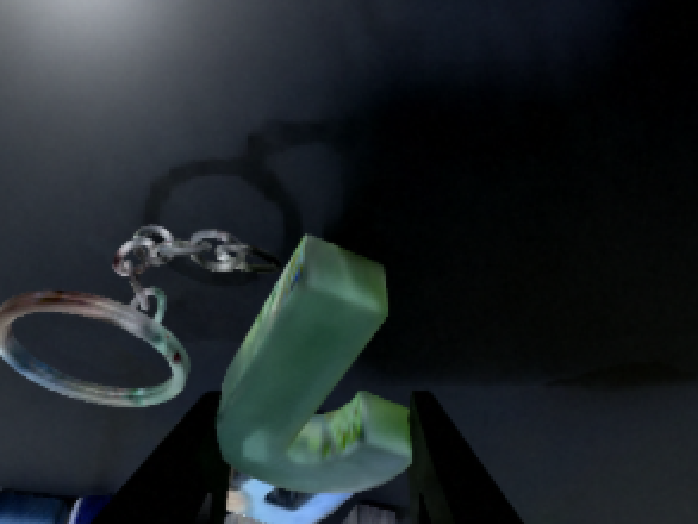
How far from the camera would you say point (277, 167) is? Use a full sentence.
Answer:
Seen from the camera, point (277, 167) lies at a depth of 4 inches.
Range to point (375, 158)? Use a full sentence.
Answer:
From where the picture was taken, point (375, 158) is about 4 inches away.
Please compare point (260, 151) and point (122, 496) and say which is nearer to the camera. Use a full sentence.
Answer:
For point (260, 151) versus point (122, 496), closer to the camera is point (122, 496).
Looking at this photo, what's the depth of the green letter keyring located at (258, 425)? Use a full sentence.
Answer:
The green letter keyring located at (258, 425) is at a depth of 3 inches.
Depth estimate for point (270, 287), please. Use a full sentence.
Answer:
Relative to the camera, point (270, 287) sits at a depth of 4 inches.
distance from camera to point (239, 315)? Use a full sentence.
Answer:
From the look of it, point (239, 315) is 4 inches from the camera.
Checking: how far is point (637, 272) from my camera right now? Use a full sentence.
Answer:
Along the camera's viewing axis, point (637, 272) is 4 inches out.
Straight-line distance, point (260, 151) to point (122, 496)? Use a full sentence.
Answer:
The actual distance between point (260, 151) and point (122, 496) is close to 2 inches.
